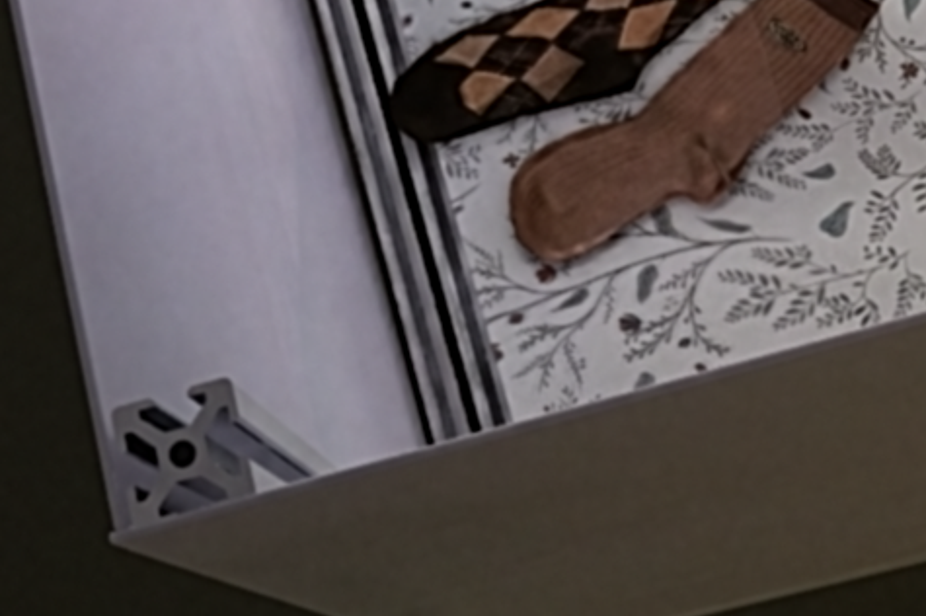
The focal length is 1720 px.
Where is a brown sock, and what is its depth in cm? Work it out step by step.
Position in the image: (771, 34)
Edge pixels: (668, 81), (738, 176)
Size in the image = √((738 − 668)² + (176 − 81)²) = 118 px
Physical size ≈ 9.3 cm
Distance from the camera = focal length × physical size ÷ size in the image = 1720 × 9.3 ÷ 118 = 135.6 cm
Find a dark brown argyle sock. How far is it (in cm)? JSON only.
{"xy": [583, 38], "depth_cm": 137.0}
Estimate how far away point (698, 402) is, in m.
0.399
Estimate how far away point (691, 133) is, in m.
1.330
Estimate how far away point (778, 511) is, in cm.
68.9
